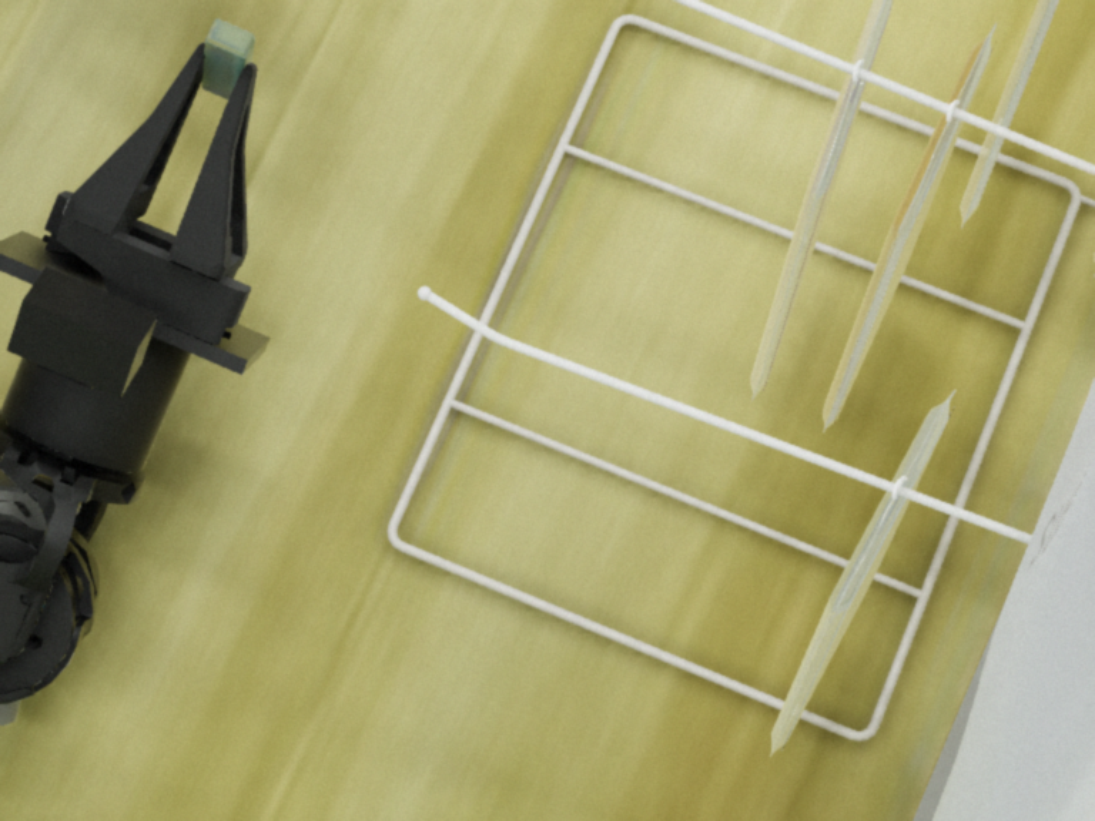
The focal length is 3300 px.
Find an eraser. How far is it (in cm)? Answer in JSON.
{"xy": [220, 40], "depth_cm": 117.9}
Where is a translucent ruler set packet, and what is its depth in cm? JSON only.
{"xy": [1003, 113], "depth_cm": 121.8}
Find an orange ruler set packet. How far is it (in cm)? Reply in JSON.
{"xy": [870, 321], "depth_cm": 117.2}
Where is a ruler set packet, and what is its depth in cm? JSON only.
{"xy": [800, 693], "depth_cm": 115.4}
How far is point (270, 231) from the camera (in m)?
1.367
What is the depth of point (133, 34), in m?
1.392
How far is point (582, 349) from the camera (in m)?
1.355
